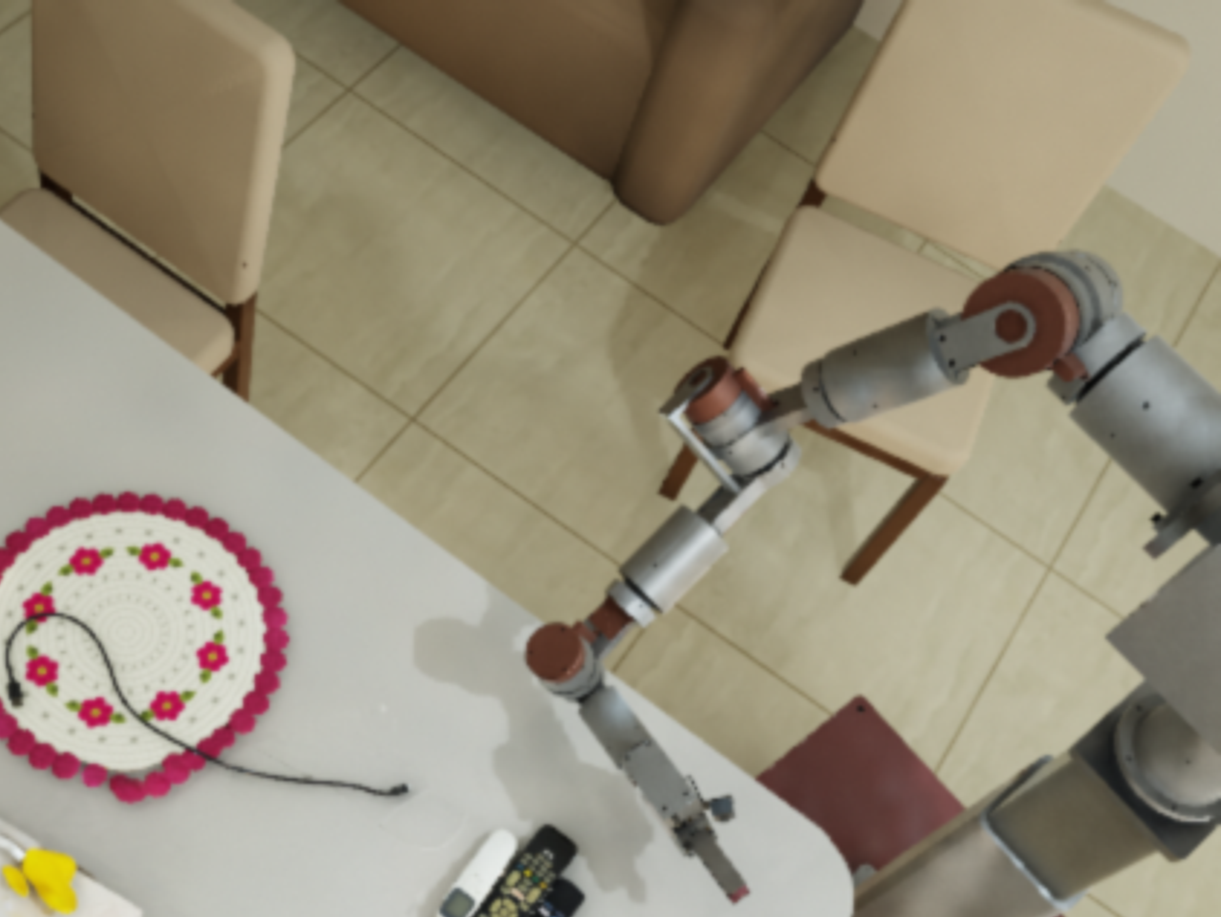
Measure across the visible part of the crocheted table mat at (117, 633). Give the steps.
Actual span ≈ 37.4 cm
Edges: (28, 519), (214, 757)
Apparent span = √((214 - 28)² + (757 - 519)²) = 302 px
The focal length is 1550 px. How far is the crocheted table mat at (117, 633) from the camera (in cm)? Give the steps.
Depth = focal length × actual span / apparent span = 1550 × 37.4 / 302 = 192.0 cm
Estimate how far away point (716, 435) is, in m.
1.688
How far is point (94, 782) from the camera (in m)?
1.734
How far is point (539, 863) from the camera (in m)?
1.765
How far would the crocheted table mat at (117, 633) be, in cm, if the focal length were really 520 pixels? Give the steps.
Depth = focal length × actual span / apparent span = 520 × 37.4 / 302 = 64.4 cm
